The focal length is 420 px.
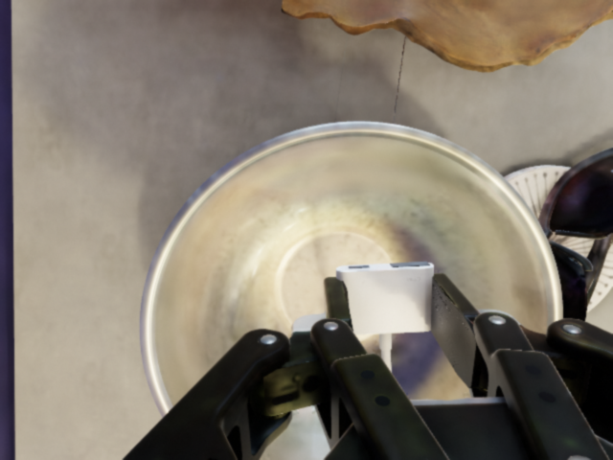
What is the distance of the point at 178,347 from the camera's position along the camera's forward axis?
214 mm

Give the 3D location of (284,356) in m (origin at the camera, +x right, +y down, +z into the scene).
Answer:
(-0.006, 0.034, 0.111)

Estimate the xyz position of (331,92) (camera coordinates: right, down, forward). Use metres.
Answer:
(0.015, -0.081, 0.246)

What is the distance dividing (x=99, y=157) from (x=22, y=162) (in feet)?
0.15

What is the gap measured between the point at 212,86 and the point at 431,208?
14.5 cm

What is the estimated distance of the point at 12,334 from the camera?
10.94 inches

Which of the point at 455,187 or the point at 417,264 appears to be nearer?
the point at 417,264

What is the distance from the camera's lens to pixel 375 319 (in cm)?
16.1

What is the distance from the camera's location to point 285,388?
11.4 centimetres

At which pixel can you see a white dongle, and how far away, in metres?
(397, 289), 0.159 metres

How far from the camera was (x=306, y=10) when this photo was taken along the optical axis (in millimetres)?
194

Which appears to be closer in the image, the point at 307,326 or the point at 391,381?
the point at 391,381

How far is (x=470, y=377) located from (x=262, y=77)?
7.60 inches

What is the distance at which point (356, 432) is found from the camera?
0.276 feet

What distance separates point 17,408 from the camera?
0.904 ft

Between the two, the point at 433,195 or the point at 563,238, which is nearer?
the point at 433,195

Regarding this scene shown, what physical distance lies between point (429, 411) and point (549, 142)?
8.87 inches

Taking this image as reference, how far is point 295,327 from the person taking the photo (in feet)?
0.43
